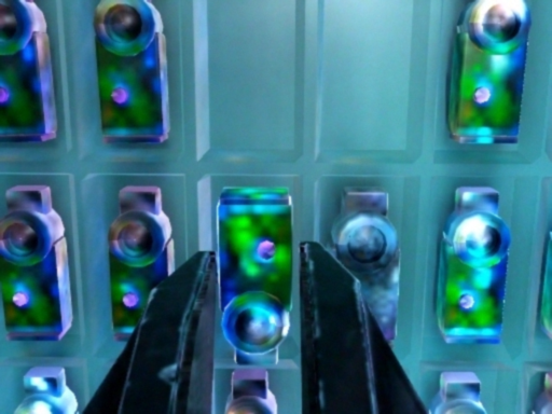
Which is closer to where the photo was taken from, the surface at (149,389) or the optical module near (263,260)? That's the surface at (149,389).
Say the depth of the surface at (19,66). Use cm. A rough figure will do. It's 12 centimetres away.
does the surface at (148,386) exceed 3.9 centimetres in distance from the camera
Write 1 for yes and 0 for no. 1
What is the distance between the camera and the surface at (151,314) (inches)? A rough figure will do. 3 inches or so.
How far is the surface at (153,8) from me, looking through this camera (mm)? Around 121 millimetres.
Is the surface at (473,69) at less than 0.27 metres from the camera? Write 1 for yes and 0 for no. 1
